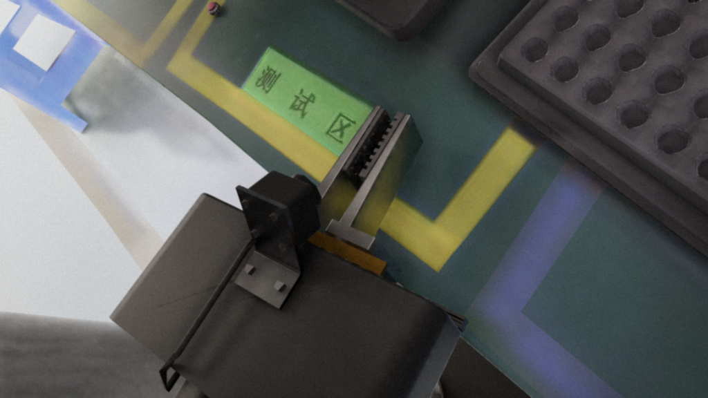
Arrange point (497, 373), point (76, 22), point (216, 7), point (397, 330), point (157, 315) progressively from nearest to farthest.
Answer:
point (397, 330) → point (157, 315) → point (216, 7) → point (497, 373) → point (76, 22)

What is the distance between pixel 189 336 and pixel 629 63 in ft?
0.72

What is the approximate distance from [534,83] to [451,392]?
80.3 centimetres

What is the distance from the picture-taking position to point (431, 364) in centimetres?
20.4

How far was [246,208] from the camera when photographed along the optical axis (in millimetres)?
213

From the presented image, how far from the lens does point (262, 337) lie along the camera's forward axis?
215mm

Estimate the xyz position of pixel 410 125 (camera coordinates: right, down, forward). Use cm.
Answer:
(2.7, -3.5, 25.9)

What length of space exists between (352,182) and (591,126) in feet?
0.36

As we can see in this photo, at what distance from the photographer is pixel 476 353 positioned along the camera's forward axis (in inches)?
37.14

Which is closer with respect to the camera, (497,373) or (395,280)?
(395,280)

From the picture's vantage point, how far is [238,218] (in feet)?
0.83

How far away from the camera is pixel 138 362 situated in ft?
1.43

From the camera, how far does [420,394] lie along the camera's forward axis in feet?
0.67

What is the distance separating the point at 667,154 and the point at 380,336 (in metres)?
0.13

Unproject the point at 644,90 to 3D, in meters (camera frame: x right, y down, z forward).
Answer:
(0.121, -0.046, 0.225)

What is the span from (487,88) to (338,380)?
160 millimetres

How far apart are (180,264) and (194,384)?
0.191 ft

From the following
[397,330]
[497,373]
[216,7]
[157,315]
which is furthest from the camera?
[497,373]

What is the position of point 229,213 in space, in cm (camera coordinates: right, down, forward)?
(-5.9, 0.7, 25.5)

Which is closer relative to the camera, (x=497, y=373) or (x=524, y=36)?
(x=524, y=36)

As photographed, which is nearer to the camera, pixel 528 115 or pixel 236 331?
pixel 236 331

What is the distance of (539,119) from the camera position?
0.826 feet

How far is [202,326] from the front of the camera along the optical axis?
228 mm
